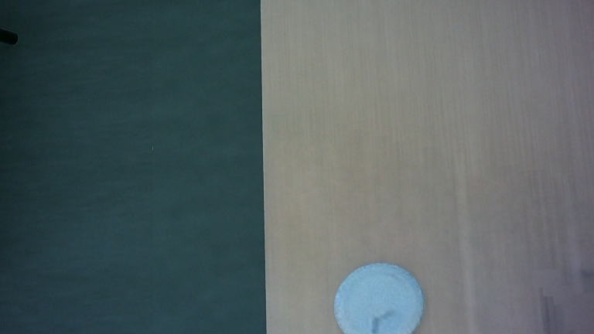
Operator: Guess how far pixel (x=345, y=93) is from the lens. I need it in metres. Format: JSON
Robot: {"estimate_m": 1.6}
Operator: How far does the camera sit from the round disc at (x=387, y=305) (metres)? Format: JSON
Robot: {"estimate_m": 1.5}
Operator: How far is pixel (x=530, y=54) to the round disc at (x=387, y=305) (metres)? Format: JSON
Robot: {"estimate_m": 0.3}
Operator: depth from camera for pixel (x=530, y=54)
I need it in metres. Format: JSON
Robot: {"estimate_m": 1.6}
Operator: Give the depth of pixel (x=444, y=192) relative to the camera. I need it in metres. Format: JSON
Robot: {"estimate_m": 1.6}
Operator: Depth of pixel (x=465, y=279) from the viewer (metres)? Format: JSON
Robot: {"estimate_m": 1.5}
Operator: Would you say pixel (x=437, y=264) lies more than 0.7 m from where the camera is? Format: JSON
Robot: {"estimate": true}
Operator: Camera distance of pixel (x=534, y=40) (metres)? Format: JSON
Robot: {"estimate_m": 1.6}
